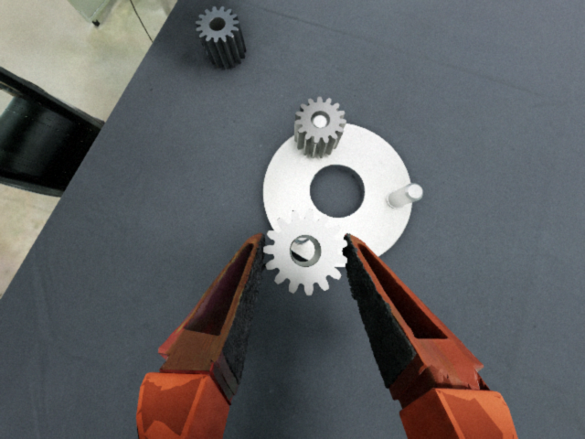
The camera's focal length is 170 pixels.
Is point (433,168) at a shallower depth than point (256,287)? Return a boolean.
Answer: False
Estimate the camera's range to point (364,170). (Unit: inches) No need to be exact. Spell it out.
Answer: Six inches.
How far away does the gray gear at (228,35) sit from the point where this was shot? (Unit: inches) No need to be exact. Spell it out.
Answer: Six inches.
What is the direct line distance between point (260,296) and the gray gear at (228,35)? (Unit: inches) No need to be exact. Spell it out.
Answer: Ten inches.
